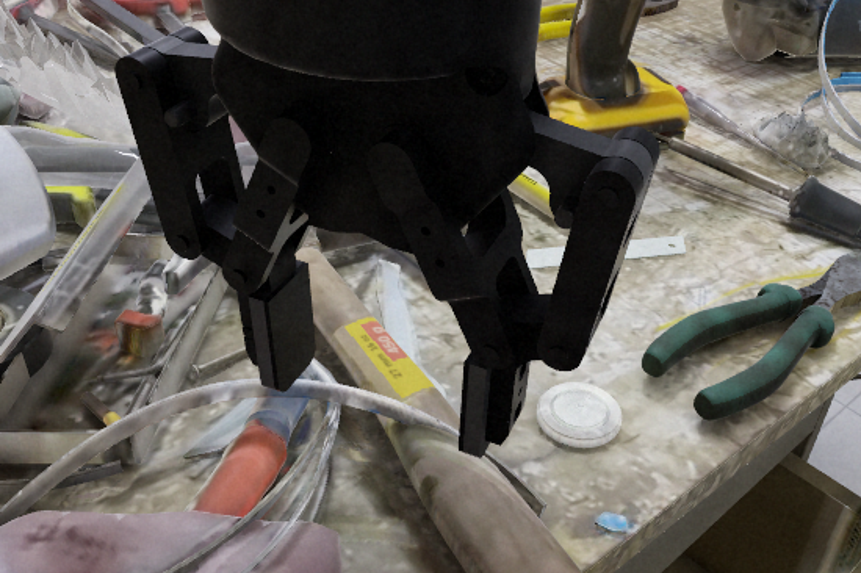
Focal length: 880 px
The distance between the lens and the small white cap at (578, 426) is 0.395 m.
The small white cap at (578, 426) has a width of 0.039 m.
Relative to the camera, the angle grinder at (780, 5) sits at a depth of 0.733 m.
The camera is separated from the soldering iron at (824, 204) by 0.547 m.
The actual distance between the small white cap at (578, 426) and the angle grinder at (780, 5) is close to 0.493 m.
